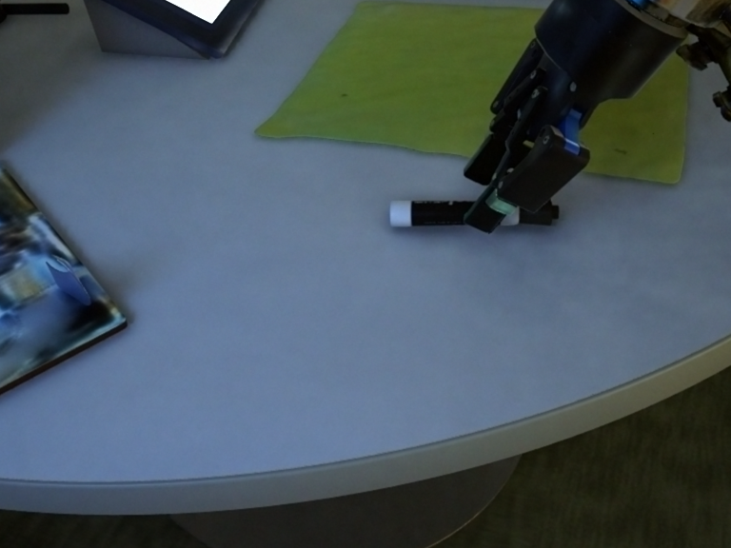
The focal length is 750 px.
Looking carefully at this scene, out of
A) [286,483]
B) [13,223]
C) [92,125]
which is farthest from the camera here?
[92,125]

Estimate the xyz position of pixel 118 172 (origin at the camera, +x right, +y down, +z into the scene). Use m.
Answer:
(-0.219, -0.090, 0.656)

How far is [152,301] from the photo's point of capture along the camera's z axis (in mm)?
520

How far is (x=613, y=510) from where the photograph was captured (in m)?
1.17

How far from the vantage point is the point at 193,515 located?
120.4 centimetres

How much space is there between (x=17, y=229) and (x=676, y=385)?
49.0 centimetres

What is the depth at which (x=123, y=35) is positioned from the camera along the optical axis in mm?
839

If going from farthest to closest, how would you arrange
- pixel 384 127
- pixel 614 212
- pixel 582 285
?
pixel 384 127, pixel 614 212, pixel 582 285

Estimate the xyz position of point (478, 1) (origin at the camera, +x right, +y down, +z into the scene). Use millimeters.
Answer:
(131, -318, 883)

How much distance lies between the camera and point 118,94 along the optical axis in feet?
2.55

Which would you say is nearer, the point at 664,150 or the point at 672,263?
the point at 672,263

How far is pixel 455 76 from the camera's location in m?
0.73

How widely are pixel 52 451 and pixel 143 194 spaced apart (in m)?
0.26

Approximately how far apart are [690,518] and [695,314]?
810mm

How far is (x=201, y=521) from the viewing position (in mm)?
1193

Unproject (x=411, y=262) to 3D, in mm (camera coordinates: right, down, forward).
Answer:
(32, -8, 531)

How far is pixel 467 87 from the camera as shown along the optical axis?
2.343 feet

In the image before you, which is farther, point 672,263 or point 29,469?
point 672,263

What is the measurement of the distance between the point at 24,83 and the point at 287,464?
0.62 meters

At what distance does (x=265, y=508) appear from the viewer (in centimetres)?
120.1

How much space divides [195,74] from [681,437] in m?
0.97

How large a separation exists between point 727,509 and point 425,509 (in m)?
0.45

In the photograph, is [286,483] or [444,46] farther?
[444,46]
